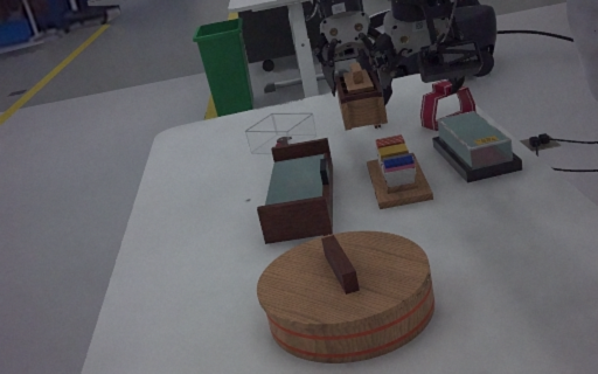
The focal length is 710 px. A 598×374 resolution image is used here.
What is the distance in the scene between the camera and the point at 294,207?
0.889m

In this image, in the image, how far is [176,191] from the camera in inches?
45.22

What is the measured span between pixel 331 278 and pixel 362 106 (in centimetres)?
36.7

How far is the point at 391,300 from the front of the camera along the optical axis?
65.4cm

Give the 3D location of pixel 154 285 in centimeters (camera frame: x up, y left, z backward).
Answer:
(-12.1, 17.7, -87.0)

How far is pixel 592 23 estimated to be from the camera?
2.903 ft

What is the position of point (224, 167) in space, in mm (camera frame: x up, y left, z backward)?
(33, 126, -1205)

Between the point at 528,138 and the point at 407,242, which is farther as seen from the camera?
the point at 528,138

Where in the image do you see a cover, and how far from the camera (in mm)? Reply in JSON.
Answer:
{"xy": [458, 137], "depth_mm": 994}

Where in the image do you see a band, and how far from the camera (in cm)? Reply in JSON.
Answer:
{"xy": [432, 97], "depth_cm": 115.9}

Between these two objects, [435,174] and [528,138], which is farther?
[528,138]

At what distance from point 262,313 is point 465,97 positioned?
0.608 m

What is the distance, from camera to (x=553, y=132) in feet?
9.294

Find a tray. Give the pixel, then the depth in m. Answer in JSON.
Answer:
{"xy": [439, 145], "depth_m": 1.062}

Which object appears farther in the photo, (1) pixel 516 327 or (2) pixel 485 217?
(2) pixel 485 217

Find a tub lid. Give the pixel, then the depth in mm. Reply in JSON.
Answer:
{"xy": [346, 285], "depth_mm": 676}

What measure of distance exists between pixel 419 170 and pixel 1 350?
1.594m

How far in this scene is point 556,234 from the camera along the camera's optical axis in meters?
0.795

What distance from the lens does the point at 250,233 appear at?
3.123 ft

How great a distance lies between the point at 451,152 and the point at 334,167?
0.185 metres

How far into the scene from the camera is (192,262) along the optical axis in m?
0.907
